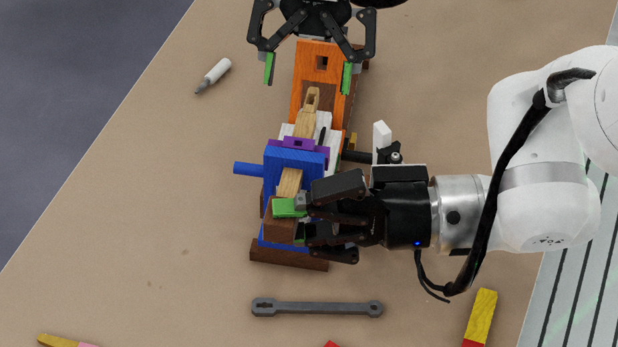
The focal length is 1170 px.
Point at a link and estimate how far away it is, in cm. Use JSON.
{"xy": [266, 301], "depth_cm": 136.2}
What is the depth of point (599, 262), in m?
1.597
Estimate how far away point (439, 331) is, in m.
1.349
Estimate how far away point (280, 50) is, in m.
1.691
